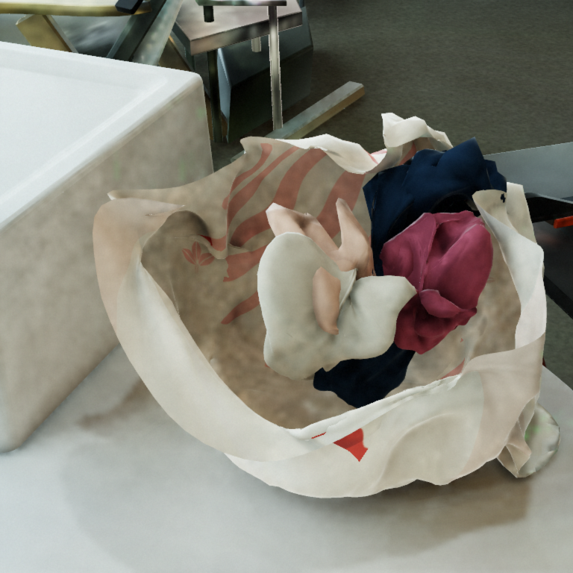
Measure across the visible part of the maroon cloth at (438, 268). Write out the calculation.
Real size ≈ 8.4 cm
Edge pixels: (429, 212), (450, 331)
Size in pixels = √((450 - 429)² + (331 - 212)²) = 121 px
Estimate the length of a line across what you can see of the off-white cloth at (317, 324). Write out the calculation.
Real size ≈ 7.9 cm
Edge pixels: (295, 380), (340, 270)
Size in pixels = √((340 - 295)² + (380 - 270)²) = 119 px
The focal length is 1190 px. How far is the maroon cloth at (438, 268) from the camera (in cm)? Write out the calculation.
Distance = focal length × real size / size in pixels = 1190 × 8.4 / 121 = 82.6 cm
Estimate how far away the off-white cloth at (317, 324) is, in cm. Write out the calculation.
Distance = focal length × real size / size in pixels = 1190 × 7.9 / 119 = 79.0 cm
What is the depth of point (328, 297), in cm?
75.8
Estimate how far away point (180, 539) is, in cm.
77.8
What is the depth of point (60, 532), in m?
0.78
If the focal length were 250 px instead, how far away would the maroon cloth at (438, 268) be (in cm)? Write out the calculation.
Distance = focal length × real size / size in pixels = 250 × 8.4 / 121 = 17.4 cm
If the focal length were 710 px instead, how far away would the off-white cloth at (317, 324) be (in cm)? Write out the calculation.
Distance = focal length × real size / size in pixels = 710 × 7.9 / 119 = 47.1 cm
